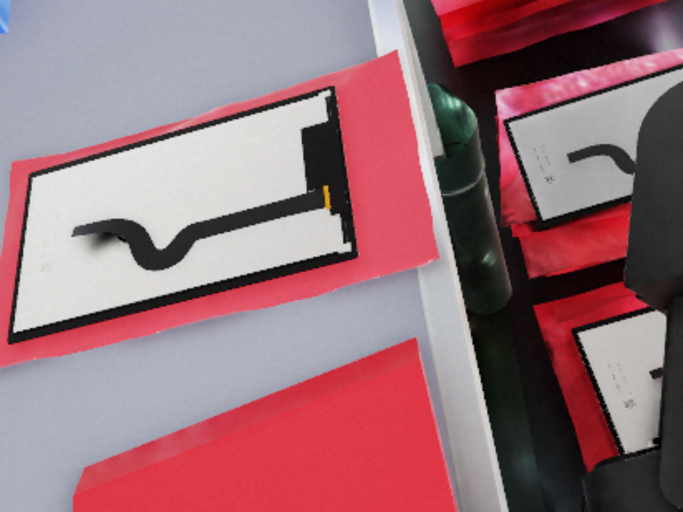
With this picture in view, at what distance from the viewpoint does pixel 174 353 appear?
0.566m

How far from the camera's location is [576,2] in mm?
1256

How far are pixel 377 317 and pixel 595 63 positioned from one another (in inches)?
31.53

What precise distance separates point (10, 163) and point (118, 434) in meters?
0.266

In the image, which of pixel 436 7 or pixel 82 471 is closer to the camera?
pixel 82 471

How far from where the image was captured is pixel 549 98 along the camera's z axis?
3.387 ft

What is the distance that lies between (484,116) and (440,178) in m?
0.386

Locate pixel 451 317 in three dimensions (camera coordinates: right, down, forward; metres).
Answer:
(0.060, 0.033, 0.529)

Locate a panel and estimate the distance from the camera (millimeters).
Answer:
(126,216), 626 millimeters

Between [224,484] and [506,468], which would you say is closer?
[224,484]

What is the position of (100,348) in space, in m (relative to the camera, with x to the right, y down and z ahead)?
(-0.147, 0.057, 0.584)

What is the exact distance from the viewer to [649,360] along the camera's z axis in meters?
0.903

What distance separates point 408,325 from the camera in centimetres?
53.5

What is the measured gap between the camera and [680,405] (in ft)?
2.148

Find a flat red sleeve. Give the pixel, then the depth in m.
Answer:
(392,221), 0.573 m

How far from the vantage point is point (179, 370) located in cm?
55.8

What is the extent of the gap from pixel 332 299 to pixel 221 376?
78 mm

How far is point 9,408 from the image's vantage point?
0.576 metres

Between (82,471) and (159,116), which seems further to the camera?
(159,116)
